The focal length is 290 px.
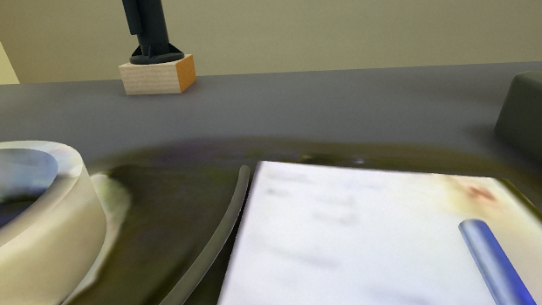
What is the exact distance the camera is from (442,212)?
3.57 inches

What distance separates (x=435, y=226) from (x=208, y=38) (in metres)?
0.775

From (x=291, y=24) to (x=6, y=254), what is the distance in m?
0.767

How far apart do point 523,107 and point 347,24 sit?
26.29 inches

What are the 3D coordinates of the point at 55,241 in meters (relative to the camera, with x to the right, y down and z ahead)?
(-0.055, 0.023, 0.070)

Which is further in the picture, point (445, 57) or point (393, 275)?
point (445, 57)

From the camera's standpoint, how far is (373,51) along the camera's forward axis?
0.759 metres

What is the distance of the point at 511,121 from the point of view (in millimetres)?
143

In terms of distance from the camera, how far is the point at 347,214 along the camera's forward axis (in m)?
0.088

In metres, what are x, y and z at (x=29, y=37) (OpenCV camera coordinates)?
(-0.667, -0.316, 0.774)

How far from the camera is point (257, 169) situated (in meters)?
0.110

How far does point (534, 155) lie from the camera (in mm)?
129

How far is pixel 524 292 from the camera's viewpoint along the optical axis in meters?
0.061

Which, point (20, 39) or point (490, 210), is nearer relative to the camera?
point (490, 210)

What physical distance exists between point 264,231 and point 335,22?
75.2cm

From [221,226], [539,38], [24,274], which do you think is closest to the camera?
[24,274]

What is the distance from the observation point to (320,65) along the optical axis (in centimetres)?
77.8
